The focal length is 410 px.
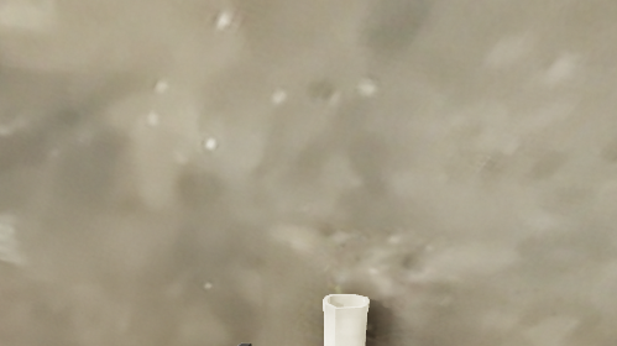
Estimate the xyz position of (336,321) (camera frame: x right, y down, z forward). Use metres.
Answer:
(0.008, 0.042, 0.113)

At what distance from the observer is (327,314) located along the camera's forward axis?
11.4 centimetres

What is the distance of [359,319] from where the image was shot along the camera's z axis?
0.114 m

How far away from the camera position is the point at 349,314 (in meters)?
0.113

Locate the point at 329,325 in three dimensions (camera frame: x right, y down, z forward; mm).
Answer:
(6, 43, 115)

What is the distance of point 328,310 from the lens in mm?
114

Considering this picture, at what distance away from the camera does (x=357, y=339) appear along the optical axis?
116mm

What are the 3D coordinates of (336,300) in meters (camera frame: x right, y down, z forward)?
(0.008, 0.037, 0.118)

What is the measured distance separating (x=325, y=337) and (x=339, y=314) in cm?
1.1

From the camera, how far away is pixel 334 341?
116mm

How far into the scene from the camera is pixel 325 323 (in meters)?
0.116

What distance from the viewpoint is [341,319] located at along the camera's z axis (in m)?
0.113

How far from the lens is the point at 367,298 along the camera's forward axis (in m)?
0.116
